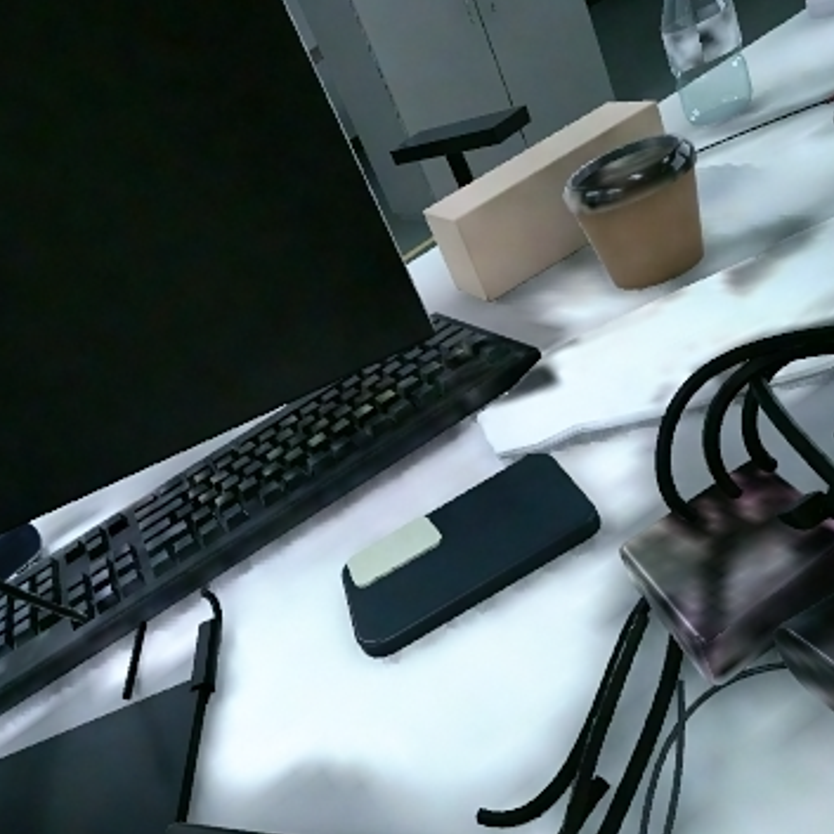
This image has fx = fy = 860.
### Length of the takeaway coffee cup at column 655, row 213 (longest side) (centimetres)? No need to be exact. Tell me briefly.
Probably 10 centimeters.

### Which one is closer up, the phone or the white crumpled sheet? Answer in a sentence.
That's the phone.

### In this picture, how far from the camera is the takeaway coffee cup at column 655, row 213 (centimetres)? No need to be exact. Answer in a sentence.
I'd estimate 53 centimeters.

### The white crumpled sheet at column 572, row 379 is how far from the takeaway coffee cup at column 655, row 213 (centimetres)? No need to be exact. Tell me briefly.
Estimated: 13 centimeters.

